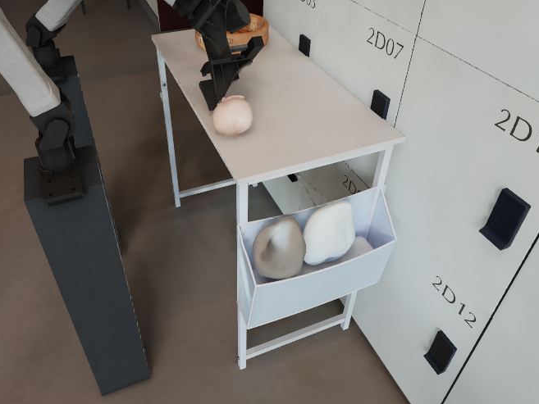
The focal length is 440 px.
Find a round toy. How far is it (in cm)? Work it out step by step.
Position in the image: (233, 110)
Edge pixels: (212, 119), (252, 111)
Size in the image = √((252 - 212)² + (119 - 111)²) = 41 px
Physical size ≈ 8.8 cm
Distance from the camera = focal length · physical size / size in the image = 440 · 8.8 / 41 = 94.4 cm
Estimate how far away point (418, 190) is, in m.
0.998
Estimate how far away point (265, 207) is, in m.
1.902
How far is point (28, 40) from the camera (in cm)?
117.3
